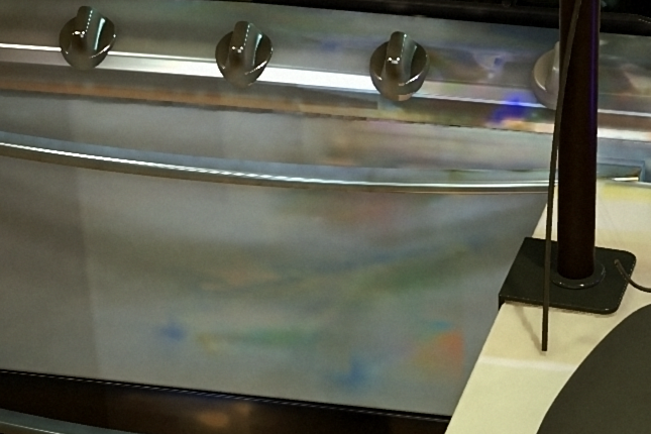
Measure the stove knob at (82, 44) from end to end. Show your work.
True span ≈ 4.8 cm
Endpoints: (68, 63), (104, 16)
Span in the image = √((104 - 68)² + (63 - 16)²) = 59 px
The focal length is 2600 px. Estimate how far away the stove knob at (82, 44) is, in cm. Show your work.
Distance from the camera = focal length · true span / span in the image = 2600 · 4.8 / 59 = 211.5 cm
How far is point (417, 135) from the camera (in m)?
2.07
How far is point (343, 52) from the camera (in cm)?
205.7
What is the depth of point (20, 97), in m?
2.11
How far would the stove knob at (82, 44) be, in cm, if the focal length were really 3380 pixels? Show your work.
Distance from the camera = focal length · true span / span in the image = 3380 · 4.8 / 59 = 275.0 cm
